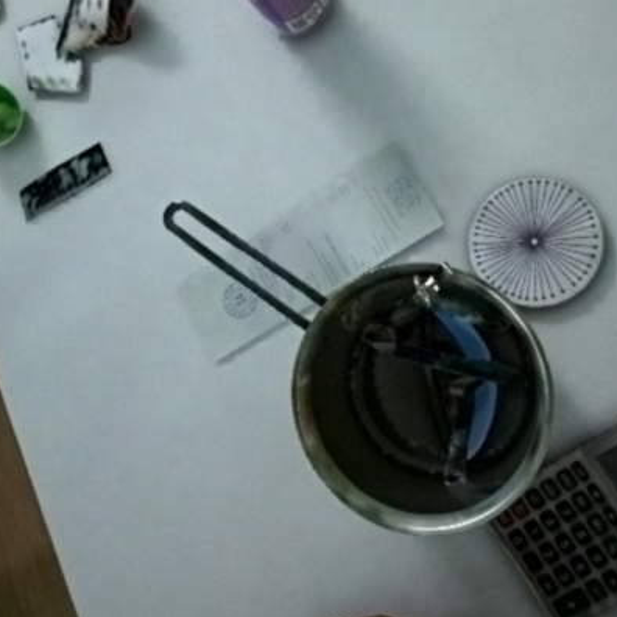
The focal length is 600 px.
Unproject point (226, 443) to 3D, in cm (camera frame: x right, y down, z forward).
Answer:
(-7.1, 11.8, 56.3)

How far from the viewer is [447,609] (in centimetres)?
49.0

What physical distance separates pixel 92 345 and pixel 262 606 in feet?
0.939

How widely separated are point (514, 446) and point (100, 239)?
43.4 centimetres

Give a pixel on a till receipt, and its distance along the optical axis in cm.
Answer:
(373, 211), 51.6 cm

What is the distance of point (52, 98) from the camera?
0.647m

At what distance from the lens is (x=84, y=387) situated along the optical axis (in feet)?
2.030

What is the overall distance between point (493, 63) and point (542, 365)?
26.9 centimetres

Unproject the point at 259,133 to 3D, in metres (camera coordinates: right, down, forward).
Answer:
(-0.045, -0.165, 0.559)

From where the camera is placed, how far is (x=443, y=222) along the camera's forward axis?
49.6cm

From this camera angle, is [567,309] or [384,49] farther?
[384,49]

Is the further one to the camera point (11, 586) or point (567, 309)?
point (11, 586)

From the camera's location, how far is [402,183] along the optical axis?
1.663 feet

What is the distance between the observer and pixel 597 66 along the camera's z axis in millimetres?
453

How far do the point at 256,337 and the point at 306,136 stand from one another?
0.188 meters

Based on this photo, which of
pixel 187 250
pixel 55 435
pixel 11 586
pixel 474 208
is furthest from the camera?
pixel 11 586

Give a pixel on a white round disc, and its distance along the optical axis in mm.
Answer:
[519,228], 465 mm

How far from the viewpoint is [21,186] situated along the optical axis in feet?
2.154

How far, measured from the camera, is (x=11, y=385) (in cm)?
65.0

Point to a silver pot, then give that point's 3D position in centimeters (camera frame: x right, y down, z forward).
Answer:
(398,455), at (7.4, 11.9, 50.2)
